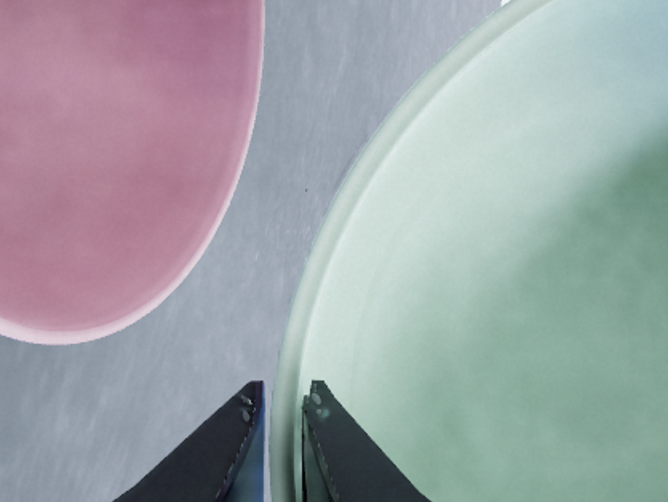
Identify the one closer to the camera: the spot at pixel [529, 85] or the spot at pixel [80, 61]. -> The spot at pixel [529, 85].
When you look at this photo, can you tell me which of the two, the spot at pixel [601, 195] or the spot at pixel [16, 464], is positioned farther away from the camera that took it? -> The spot at pixel [16, 464].
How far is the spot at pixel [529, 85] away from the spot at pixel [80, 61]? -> 15.8 centimeters.
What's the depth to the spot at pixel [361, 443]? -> 10.8 centimeters.
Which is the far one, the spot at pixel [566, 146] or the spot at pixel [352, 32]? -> The spot at pixel [352, 32].
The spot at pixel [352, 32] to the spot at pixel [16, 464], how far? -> 34.6 centimeters.
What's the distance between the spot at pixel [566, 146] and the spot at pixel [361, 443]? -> 9.6 centimeters.
